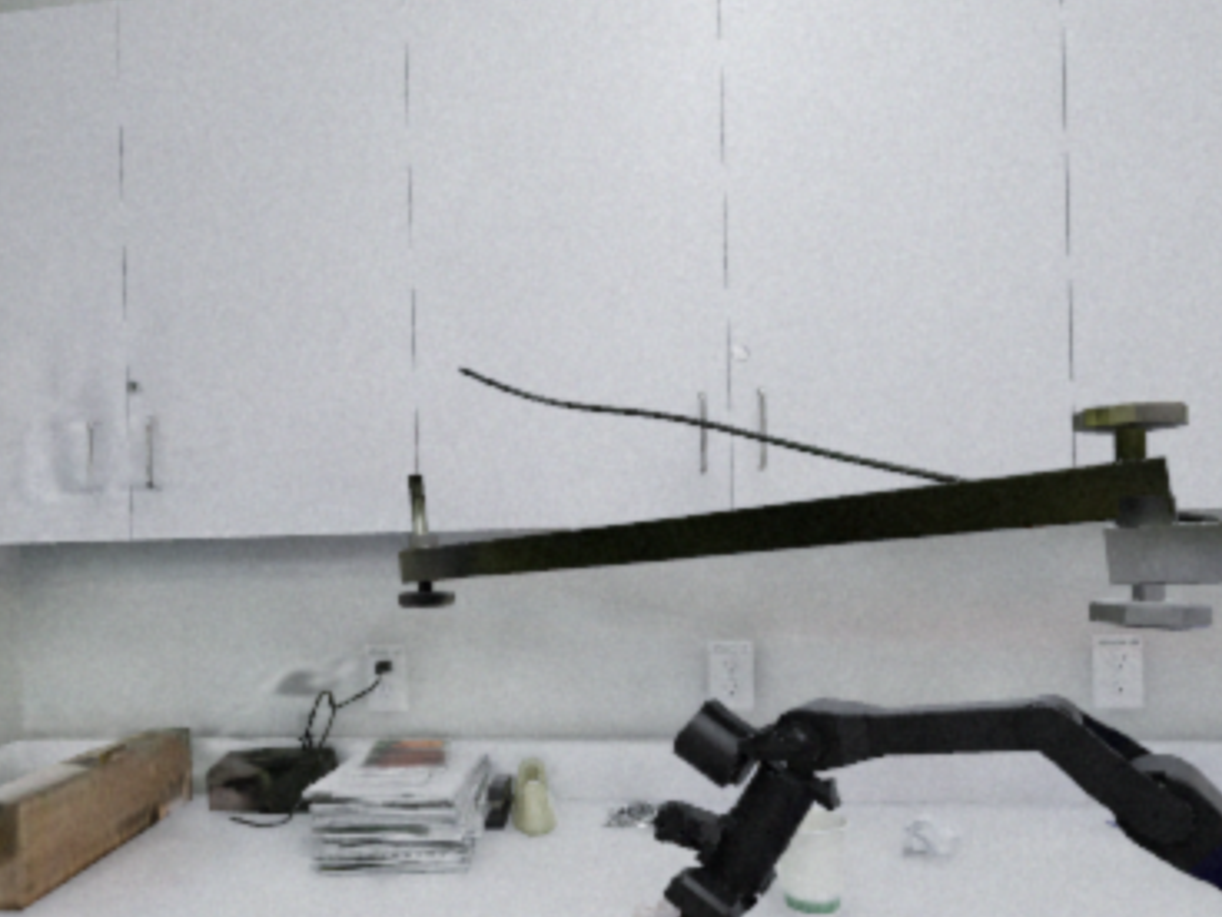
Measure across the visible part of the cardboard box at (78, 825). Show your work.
True size: about 15.1 cm
Edge pixels: (52, 764), (95, 863)
Size in pixels = sqrt((95 - 52)^2 + (863 - 764)^2) = 108 px
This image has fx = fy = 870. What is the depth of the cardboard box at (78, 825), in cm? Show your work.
Distance from the camera = focal length * true size / size in pixels = 870 * 15.1 / 108 = 121.6 cm
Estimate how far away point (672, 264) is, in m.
1.159
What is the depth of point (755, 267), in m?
1.145
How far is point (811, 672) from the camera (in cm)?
144.8
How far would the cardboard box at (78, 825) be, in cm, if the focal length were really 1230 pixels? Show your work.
Distance from the camera = focal length * true size / size in pixels = 1230 * 15.1 / 108 = 172.0 cm
